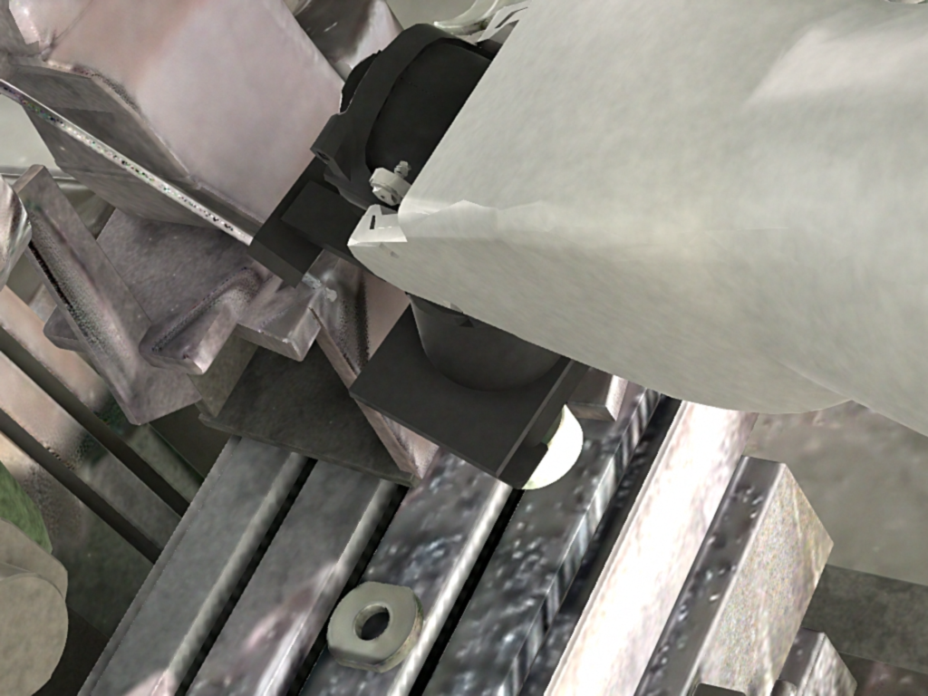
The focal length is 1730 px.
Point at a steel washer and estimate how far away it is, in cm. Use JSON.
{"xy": [376, 652], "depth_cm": 75.9}
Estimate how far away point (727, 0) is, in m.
0.410
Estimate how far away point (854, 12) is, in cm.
38.7
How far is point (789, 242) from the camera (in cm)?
36.4
